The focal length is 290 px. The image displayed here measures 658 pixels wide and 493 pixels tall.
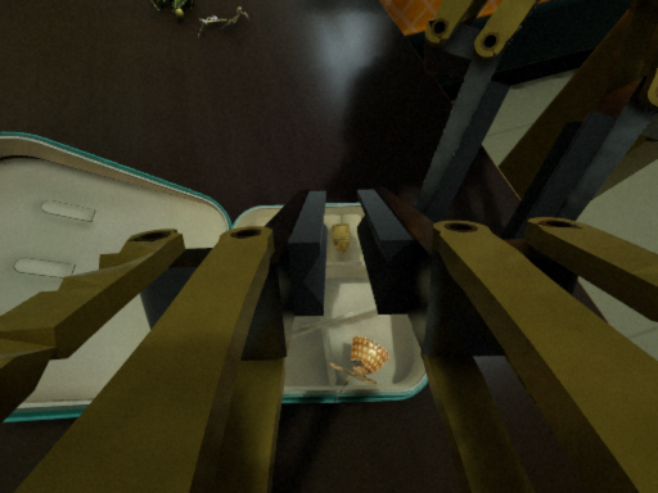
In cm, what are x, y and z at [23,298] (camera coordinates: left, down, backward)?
(10.7, 1.8, -10.1)

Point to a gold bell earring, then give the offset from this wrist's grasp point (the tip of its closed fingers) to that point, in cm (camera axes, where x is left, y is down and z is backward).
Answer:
(363,356), offset (-1.0, 6.5, 0.0)

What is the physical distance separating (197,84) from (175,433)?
27.3 cm

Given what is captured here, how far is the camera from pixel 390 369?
0.146 metres

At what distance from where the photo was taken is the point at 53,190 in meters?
0.116

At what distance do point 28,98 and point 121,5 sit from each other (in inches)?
4.89

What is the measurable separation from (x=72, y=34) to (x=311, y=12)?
21.5 cm

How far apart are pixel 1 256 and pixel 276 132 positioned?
15.9cm

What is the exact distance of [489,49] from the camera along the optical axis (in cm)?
10.2

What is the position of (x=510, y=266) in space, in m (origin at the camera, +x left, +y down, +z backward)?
(-0.024, 0.003, -0.039)

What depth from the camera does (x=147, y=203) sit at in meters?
0.133

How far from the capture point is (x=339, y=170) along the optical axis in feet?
0.646

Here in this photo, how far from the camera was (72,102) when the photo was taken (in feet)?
0.745

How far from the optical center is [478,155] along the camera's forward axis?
19.8 centimetres

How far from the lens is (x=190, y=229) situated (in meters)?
0.140

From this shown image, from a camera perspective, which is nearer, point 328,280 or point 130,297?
point 130,297

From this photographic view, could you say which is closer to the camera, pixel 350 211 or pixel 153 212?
pixel 153 212

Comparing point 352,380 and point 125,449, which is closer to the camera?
point 125,449
